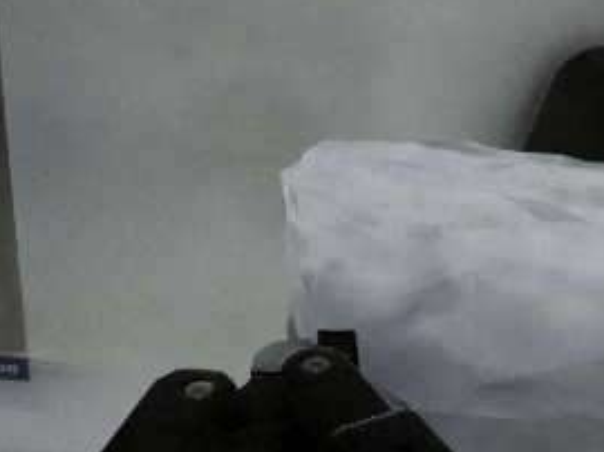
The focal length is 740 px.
Q: Is distance camera to pixel x=278, y=215 smaller than 40 in?
[A] No
[B] Yes
A: B
Q: Which one is more in the foreground, pixel x=34, y=439 or pixel x=175, y=153?
[A] pixel x=175, y=153
[B] pixel x=34, y=439
A: A
Q: Quick sanity check: pixel x=477, y=383 more than 6.3 in out from the camera?
[A] Yes
[B] No
A: B
Q: Would you say pixel x=403, y=34 or pixel x=408, y=240 is farther from the camera?
[A] pixel x=408, y=240
[B] pixel x=403, y=34
A: B
Q: What's the length of the vector from pixel x=175, y=153 to pixel x=408, y=240?
[A] 11 in
[B] 4 in
[C] 17 in
[D] 7 in
A: A
Q: Can you tell how far pixel x=307, y=233 is from the camera?
[A] 12 in
[B] 6 in
A: B
